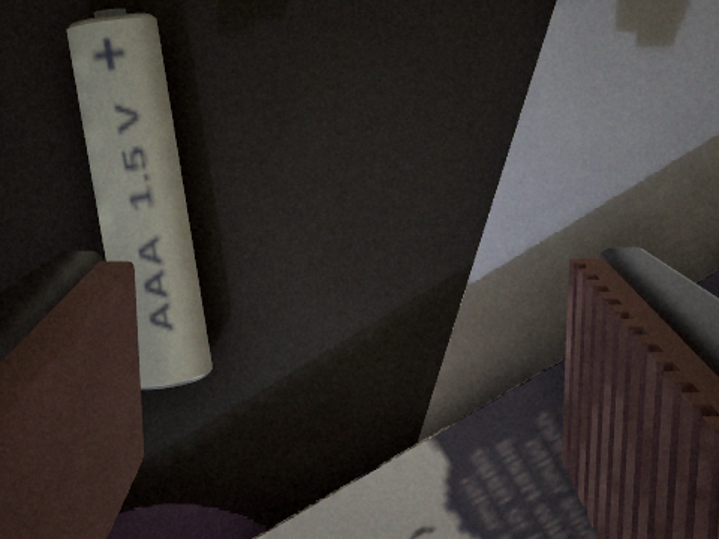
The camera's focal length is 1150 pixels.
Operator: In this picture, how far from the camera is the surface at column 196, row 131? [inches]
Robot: 5.5 inches
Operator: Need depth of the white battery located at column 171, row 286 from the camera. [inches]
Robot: 5.3 inches
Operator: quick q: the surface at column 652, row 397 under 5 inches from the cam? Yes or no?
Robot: yes
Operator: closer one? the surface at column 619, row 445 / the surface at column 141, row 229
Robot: the surface at column 619, row 445
